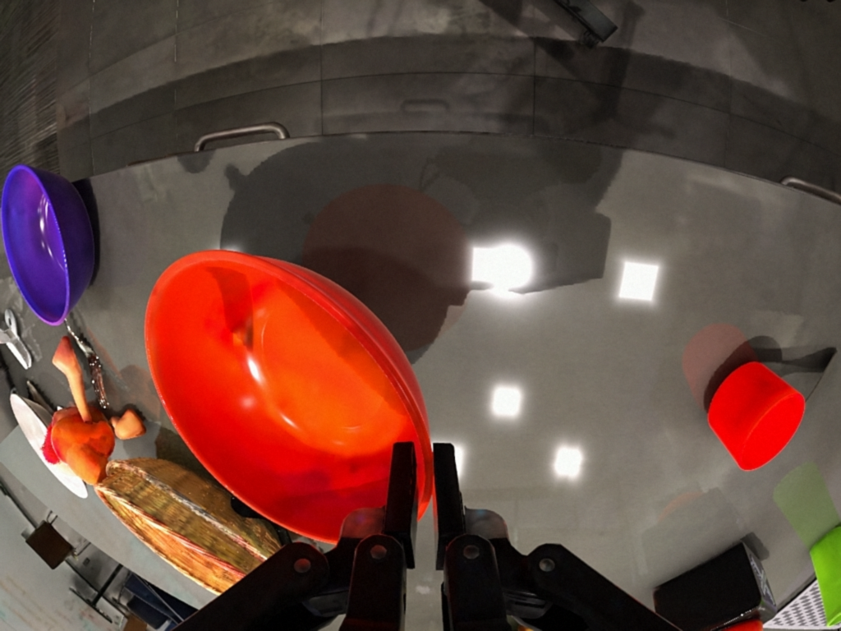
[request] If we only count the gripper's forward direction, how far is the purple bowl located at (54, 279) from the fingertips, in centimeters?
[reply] 15.1 cm.
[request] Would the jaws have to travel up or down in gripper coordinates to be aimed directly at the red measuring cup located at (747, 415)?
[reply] Down.
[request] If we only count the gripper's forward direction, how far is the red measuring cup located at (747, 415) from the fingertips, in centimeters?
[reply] 2.2 cm.
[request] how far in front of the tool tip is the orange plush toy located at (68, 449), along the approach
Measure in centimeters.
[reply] 9.1 cm.
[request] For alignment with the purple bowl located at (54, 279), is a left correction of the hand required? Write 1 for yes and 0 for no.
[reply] 1
